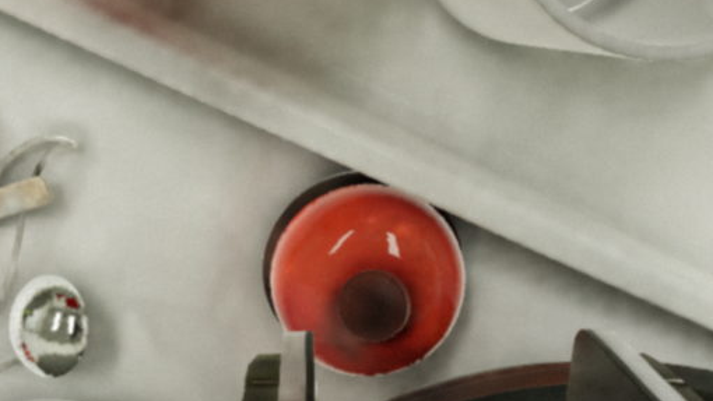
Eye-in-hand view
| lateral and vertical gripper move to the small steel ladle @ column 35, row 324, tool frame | left 0.12 m, down 0.03 m |
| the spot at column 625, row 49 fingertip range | 0.08 m |
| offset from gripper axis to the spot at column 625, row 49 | right 0.03 m, up 0.07 m |
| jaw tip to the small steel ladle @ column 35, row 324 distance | 0.15 m |
